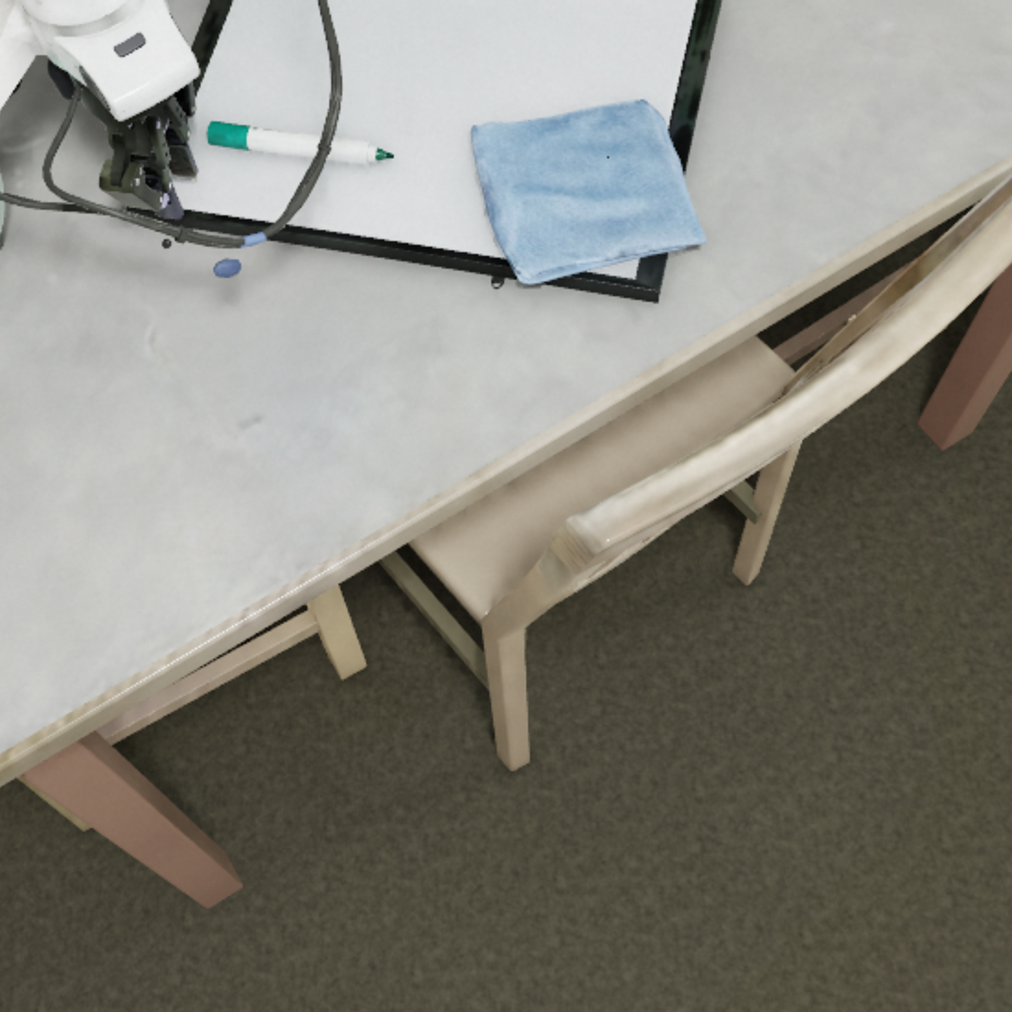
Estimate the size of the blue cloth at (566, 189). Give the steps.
Actual size ~ 15.5 cm
Endpoints: (485, 208), (680, 163)
Size in pixels = sqrt((680 - 485)**2 + (208 - 163)**2) = 200 px
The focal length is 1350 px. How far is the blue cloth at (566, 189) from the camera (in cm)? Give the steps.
Distance = focal length * actual size / size in pixels = 1350 * 15.5 / 200 = 104.6 cm
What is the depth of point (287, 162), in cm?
109.9
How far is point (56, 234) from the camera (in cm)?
111.1
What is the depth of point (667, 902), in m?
1.573
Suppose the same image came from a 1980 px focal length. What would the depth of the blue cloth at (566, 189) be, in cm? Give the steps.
Distance = focal length * actual size / size in pixels = 1980 * 15.5 / 200 = 153.4 cm
